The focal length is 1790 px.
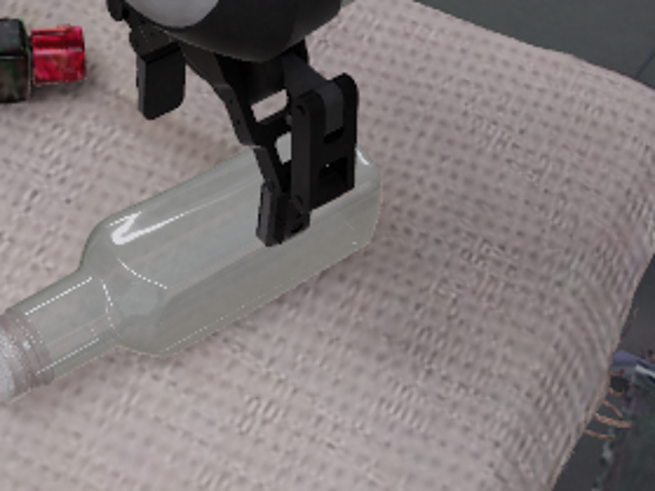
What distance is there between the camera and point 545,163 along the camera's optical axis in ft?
3.124

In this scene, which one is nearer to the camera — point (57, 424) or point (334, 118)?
point (334, 118)

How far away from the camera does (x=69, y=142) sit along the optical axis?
92.8cm

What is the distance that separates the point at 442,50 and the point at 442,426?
9.88 inches

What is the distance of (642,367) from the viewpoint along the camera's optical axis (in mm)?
1683

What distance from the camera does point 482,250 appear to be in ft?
2.983

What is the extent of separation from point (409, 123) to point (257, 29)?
45.4cm

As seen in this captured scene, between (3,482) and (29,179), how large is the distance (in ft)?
0.599

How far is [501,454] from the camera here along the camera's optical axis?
2.730 ft

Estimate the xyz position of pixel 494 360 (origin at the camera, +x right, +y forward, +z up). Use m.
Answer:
(0.079, 0.865, -0.055)

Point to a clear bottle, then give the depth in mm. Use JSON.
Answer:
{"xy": [137, 299], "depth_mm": 802}

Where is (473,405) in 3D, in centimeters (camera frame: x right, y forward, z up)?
(6.8, 84.7, -7.5)

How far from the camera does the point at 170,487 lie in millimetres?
800

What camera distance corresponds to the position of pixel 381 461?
2.694ft

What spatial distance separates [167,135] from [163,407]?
0.568 feet

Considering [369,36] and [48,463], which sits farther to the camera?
[369,36]

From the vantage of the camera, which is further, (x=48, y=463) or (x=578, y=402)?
(x=578, y=402)

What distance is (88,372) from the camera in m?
0.835
